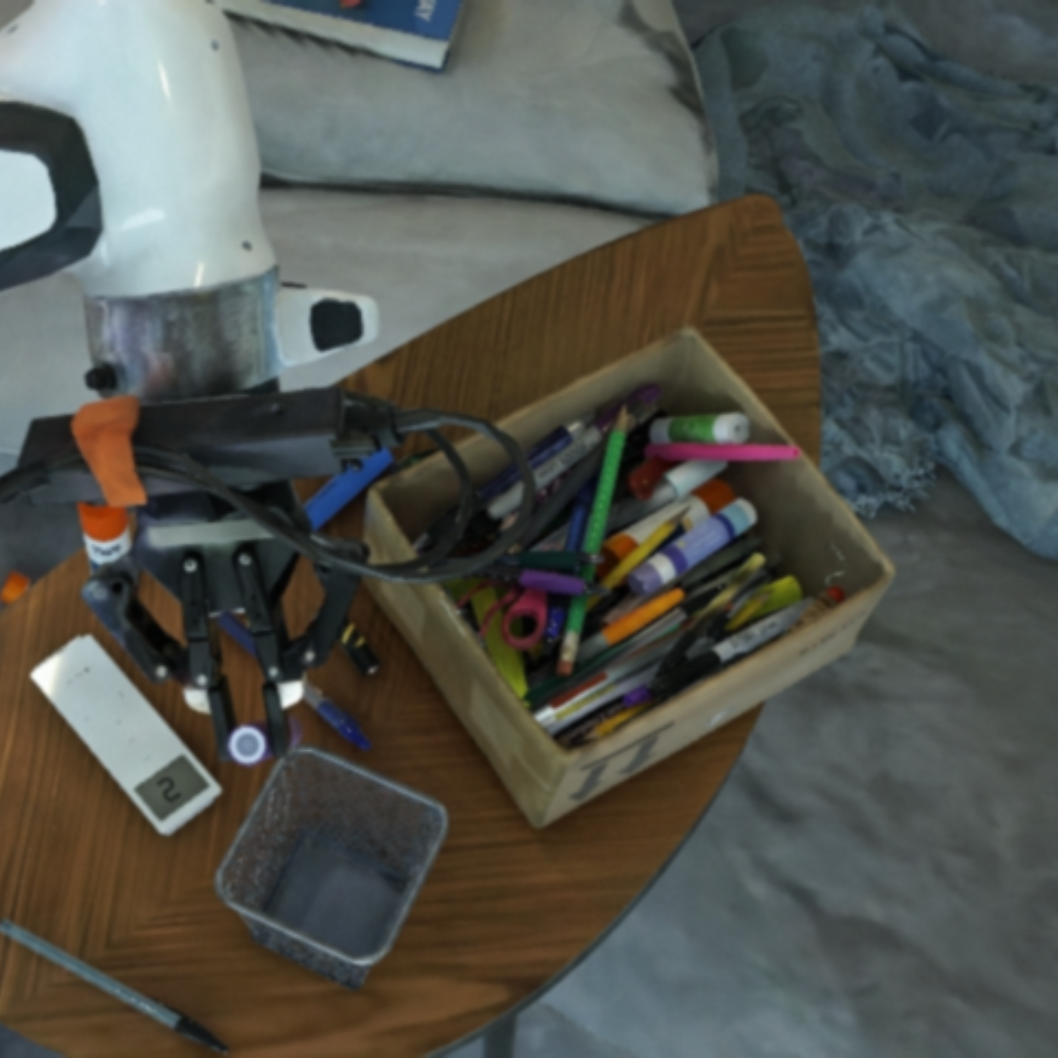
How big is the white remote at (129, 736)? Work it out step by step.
Physical span ≈ 12.9 cm
Edge pixels: (59, 652), (193, 813)
Span in the image = √((193 − 59)² + (813 − 652)²) = 209 px
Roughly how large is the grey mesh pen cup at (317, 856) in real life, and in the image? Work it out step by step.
Physical span ≈ 9.8 cm
Edge pixels: (244, 820), (411, 903)
Span in the image = √((411 − 244)² + (903 − 820)²) = 186 px
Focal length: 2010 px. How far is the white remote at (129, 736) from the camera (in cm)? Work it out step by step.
Depth = focal length × physical span ÷ span in the image = 2010 × 12.9 ÷ 209 = 124.1 cm
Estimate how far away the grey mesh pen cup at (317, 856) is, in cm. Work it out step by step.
Depth = focal length × physical span ÷ span in the image = 2010 × 9.8 ÷ 186 = 105.9 cm
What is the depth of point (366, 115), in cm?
174.3
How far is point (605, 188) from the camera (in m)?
1.800
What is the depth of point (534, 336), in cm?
134.1
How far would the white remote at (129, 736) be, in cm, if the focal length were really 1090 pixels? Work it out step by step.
Depth = focal length × physical span ÷ span in the image = 1090 × 12.9 ÷ 209 = 67.3 cm
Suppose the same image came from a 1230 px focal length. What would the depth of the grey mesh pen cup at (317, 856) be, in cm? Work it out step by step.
Depth = focal length × physical span ÷ span in the image = 1230 × 9.8 ÷ 186 = 64.8 cm
